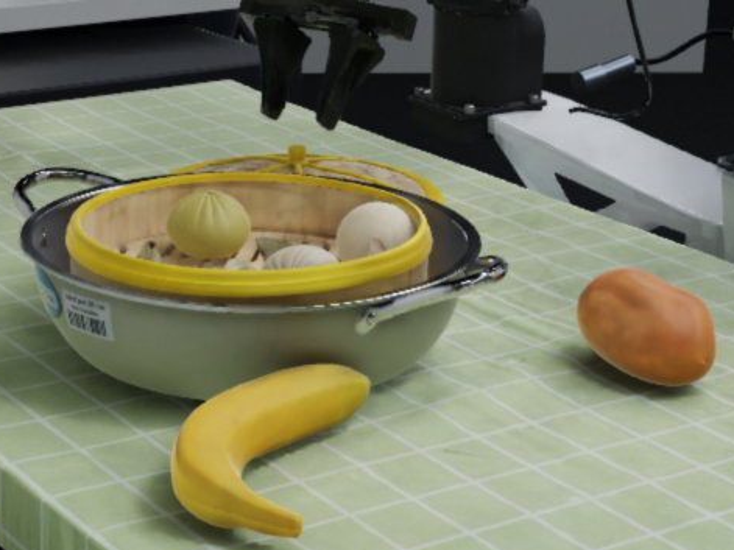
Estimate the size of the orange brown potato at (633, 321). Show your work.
Actual size ≈ 8.9 cm
Edge pixels: (579, 296), (714, 358)
Apparent size = √((714 − 579)² + (358 − 296)²) = 149 px
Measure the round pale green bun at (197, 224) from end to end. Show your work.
Actual size ≈ 5.3 cm
Edge pixels: (165, 224), (250, 224)
Apparent size = 250 − 165 = 85 px
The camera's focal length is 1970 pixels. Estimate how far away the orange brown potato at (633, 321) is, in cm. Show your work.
Distance = focal length × actual size / apparent size = 1970 × 8.9 / 149 = 117.7 cm
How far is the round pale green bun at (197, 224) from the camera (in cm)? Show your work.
Distance = focal length × actual size / apparent size = 1970 × 5.3 / 85 = 122.8 cm
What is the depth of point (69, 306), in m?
1.125
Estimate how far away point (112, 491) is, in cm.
101.0
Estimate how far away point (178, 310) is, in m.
1.079
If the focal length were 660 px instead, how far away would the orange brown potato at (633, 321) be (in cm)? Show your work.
Distance = focal length × actual size / apparent size = 660 × 8.9 / 149 = 39.4 cm
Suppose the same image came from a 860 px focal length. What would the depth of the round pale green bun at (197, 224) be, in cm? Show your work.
Distance = focal length × actual size / apparent size = 860 × 5.3 / 85 = 53.6 cm
